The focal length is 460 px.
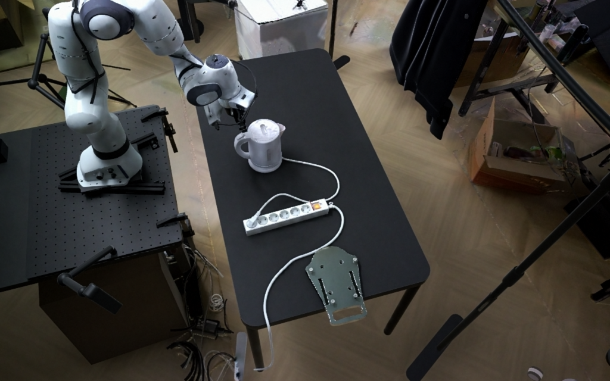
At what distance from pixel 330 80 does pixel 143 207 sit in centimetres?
107.3

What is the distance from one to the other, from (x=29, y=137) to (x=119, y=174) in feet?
1.631

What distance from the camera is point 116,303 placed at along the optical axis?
1.205m

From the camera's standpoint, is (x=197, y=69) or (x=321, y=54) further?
(x=321, y=54)

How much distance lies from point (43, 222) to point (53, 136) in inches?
15.39

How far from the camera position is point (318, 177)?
185.2 centimetres

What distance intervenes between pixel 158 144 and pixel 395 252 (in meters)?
0.982

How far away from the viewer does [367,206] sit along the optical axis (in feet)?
5.841

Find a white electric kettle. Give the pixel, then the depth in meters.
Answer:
(264, 151), 1.751 meters

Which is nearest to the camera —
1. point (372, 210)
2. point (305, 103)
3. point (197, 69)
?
point (197, 69)

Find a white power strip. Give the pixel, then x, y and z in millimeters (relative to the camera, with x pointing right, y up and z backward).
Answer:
(276,217), at (-106, -102, -1712)

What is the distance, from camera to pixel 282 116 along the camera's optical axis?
203.1 centimetres

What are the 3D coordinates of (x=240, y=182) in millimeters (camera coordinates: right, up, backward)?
(-256, 32, -1825)

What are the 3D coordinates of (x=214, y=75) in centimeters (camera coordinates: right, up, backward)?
(-27.9, 35.5, -141.2)

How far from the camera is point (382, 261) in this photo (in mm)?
1650

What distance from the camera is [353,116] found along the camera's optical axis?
2044 millimetres

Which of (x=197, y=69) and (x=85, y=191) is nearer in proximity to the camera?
(x=197, y=69)

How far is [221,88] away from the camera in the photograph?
4.779 ft

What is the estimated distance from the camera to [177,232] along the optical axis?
60.46 inches
